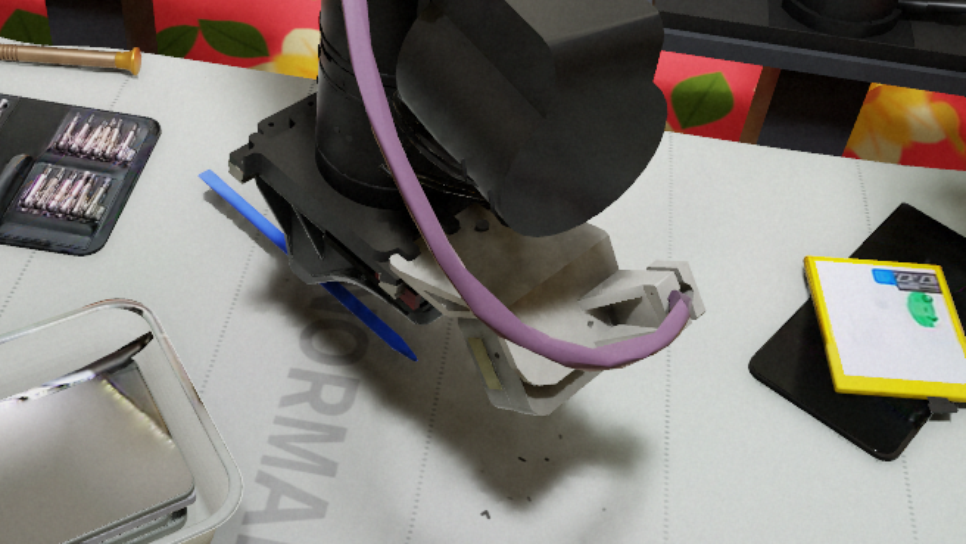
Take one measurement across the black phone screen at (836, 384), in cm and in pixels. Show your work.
Real size ~ 7.3 cm
Edges: (776, 331), (906, 447)
Size in pixels = sqrt((906 - 776)**2 + (447 - 331)**2) = 174 px
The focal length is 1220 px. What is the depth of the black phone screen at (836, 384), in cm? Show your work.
Distance = focal length * real size / size in pixels = 1220 * 7.3 / 174 = 51.2 cm
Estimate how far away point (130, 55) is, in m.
0.650
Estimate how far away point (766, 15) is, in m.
0.686
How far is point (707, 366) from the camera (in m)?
0.535
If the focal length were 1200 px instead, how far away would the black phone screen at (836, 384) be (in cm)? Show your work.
Distance = focal length * real size / size in pixels = 1200 * 7.3 / 174 = 50.3 cm
